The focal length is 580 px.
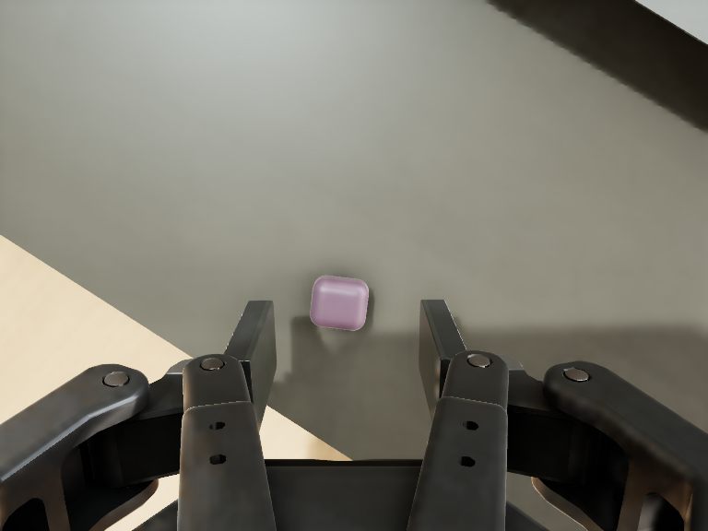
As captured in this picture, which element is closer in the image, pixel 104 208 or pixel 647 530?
pixel 647 530

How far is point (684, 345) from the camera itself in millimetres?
196

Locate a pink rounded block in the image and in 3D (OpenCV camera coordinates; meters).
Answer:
(345, 295), at (-0.003, 0.009, 0.183)

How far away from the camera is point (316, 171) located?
188mm

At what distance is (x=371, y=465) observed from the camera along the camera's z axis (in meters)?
0.095

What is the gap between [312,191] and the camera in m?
0.189

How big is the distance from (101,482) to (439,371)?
0.073m

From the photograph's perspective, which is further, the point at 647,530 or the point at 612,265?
the point at 612,265

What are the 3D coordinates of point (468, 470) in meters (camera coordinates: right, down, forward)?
(0.016, 0.029, 0.082)

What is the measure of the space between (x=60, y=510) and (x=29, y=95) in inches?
5.46

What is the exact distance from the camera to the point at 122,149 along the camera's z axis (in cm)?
18.8

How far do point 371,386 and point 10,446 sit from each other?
12.5 centimetres

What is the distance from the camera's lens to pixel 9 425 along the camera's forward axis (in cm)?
9.8

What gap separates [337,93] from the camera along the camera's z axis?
183 millimetres

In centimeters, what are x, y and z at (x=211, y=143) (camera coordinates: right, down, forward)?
(-4.5, -3.9, 18.7)

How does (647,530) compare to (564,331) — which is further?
(564,331)

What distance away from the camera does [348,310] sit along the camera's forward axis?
0.184m

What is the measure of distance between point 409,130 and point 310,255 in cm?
5.2
